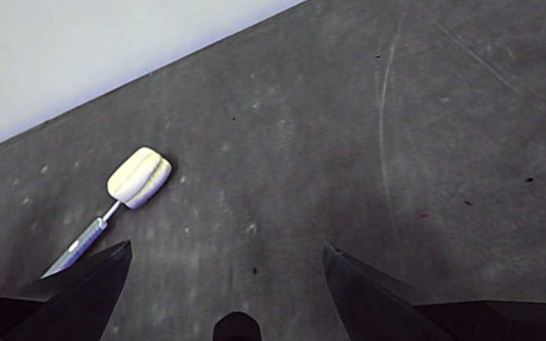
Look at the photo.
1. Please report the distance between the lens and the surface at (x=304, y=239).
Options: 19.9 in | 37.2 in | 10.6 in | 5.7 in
10.6 in
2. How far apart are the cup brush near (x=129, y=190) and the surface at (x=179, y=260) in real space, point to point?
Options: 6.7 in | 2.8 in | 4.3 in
4.3 in
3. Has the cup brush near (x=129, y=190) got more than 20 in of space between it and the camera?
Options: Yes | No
No
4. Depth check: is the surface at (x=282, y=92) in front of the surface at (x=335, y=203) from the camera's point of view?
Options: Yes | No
No
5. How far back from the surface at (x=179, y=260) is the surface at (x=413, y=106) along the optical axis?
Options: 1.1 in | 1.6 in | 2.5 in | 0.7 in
2.5 in
